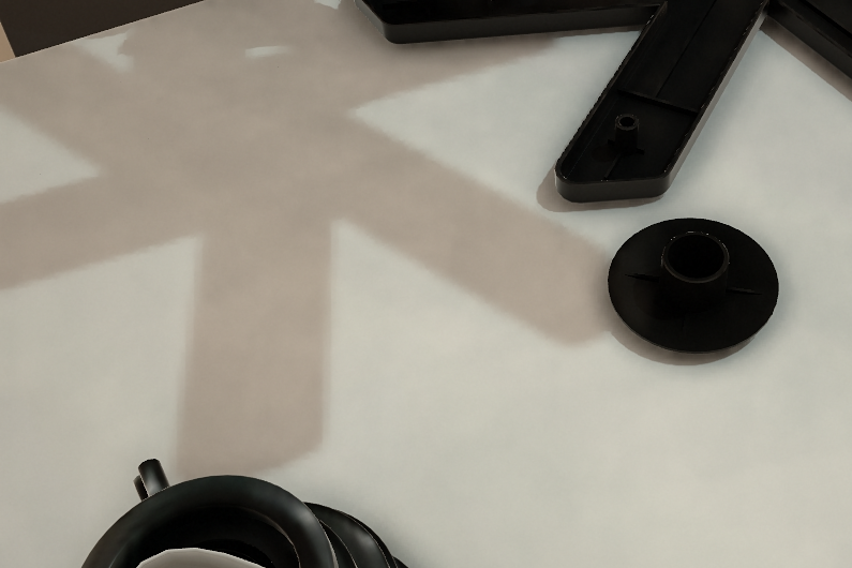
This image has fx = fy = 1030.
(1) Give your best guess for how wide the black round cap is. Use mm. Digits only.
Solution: 51
